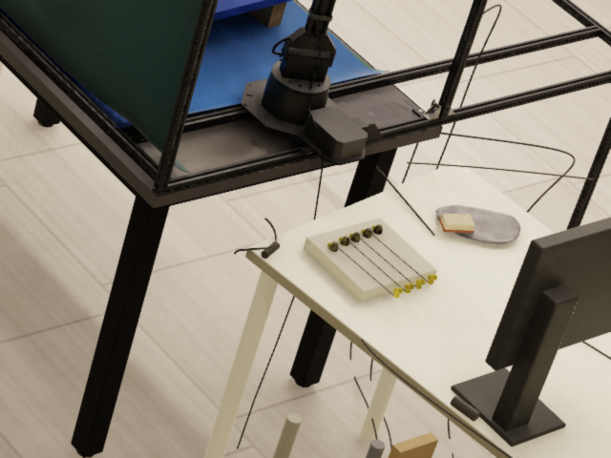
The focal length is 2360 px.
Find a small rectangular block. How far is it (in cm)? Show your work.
Position in the image: (448, 223)
Edge pixels: (440, 223), (474, 223)
Span in the image = 474 − 440 = 34 px
True span ≈ 6.7 cm
Depth = focal length × true span ÷ span in the image = 2360 × 6.7 ÷ 34 = 465.1 cm
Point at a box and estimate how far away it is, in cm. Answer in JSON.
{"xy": [365, 256], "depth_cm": 444.7}
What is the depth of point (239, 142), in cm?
468.6
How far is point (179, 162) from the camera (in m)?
4.522
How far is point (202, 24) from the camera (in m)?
4.245
